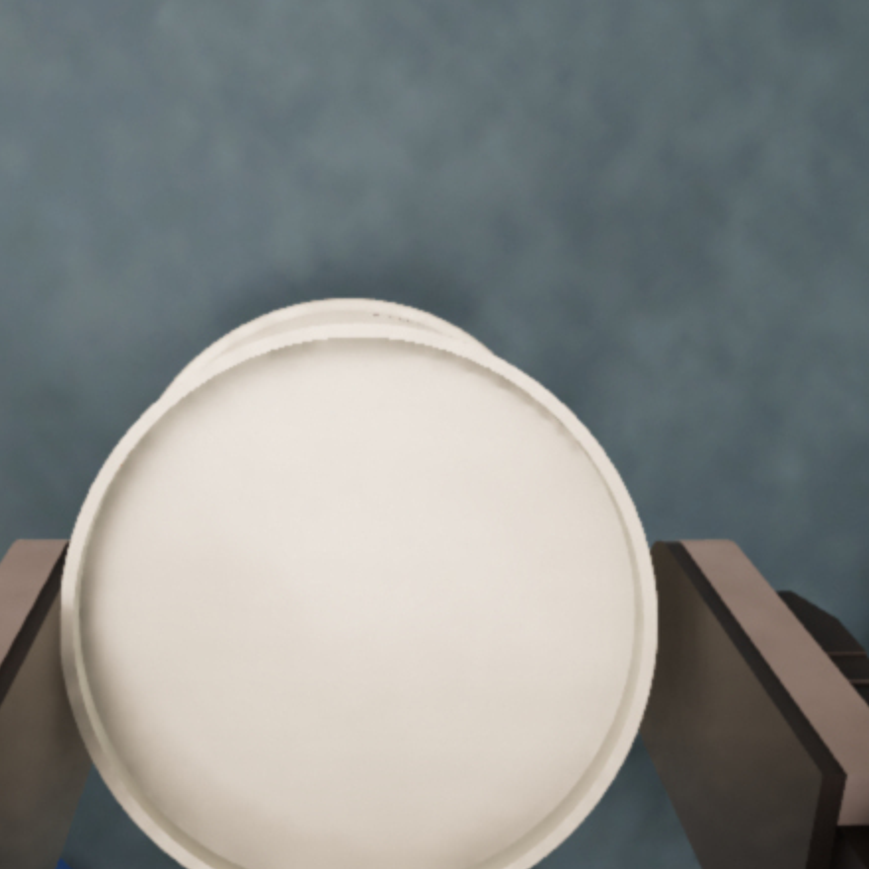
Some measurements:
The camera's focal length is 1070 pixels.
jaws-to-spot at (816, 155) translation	Right 3.2 inches; up 1.4 inches; forward 4.0 inches.
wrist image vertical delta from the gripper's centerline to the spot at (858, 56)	Up 2.0 inches.
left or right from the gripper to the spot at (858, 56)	Right.
